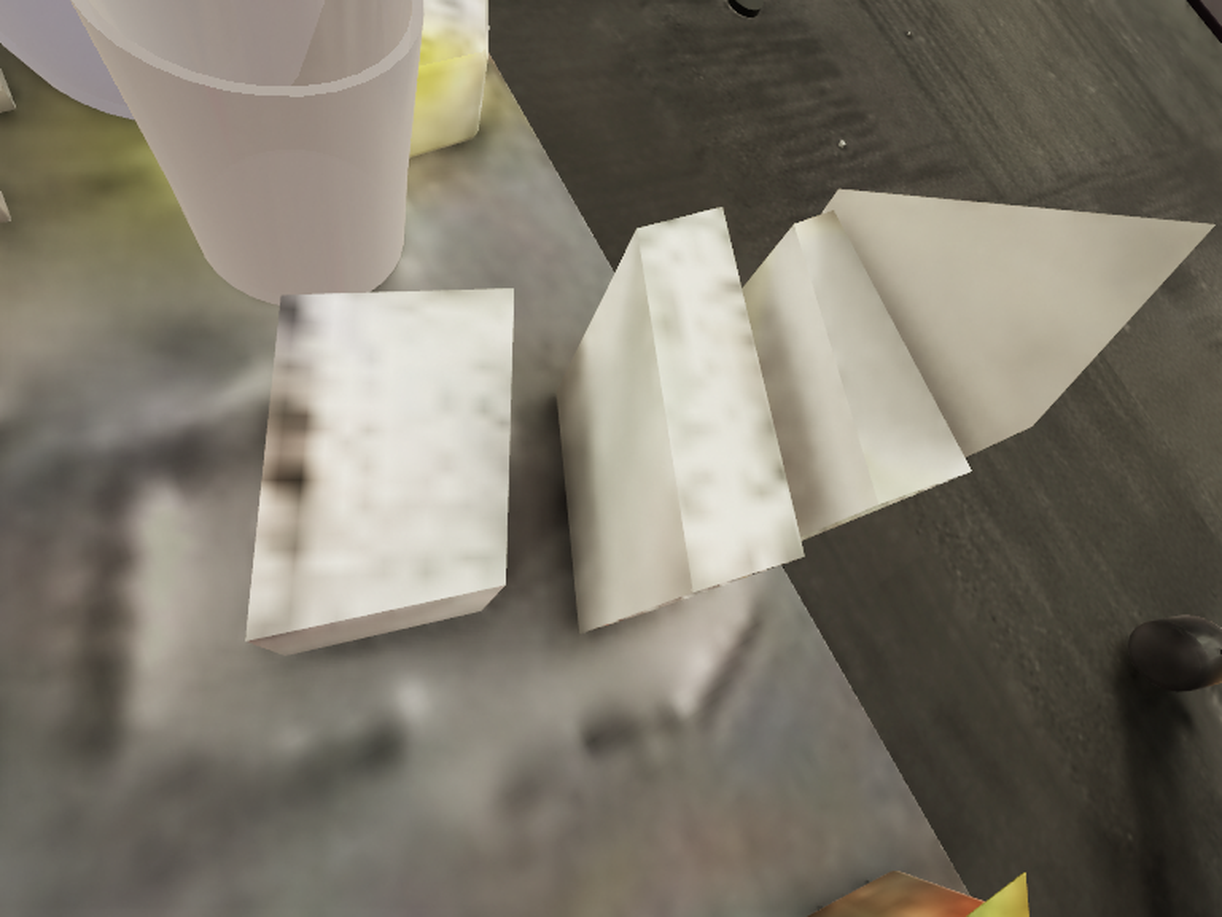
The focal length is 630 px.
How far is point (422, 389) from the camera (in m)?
0.172
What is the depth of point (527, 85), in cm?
50.9
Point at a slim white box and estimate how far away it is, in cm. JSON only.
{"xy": [661, 398], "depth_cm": 14.7}
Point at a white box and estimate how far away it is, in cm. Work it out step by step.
Position in the image: (867, 317)
Opposite edges: (932, 197), (1026, 428)
Size in the image = √((1026 − 932)² + (428 − 197)²) = 249 px
Real size ≈ 6.2 cm
Distance = focal length × real size / size in the image = 630 × 6.2 / 249 = 15.7 cm
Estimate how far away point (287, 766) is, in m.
0.181
